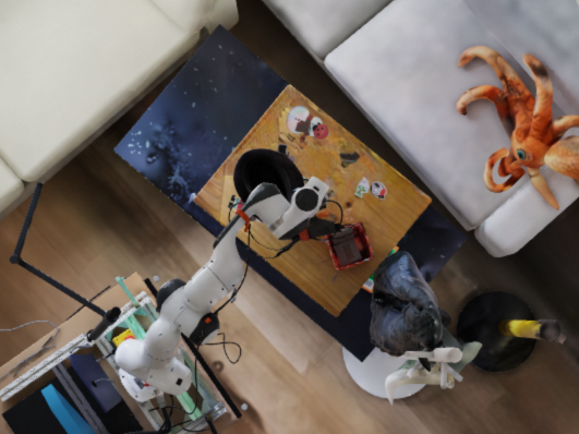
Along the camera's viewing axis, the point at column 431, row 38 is 16.8 feet out.
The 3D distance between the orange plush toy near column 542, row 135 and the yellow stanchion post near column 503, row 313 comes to 2.8 feet.
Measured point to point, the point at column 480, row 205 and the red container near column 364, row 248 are 2.4 feet apart.
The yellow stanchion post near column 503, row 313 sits 17.8 feet from the camera.
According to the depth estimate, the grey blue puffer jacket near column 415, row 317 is 13.6 feet from the camera.
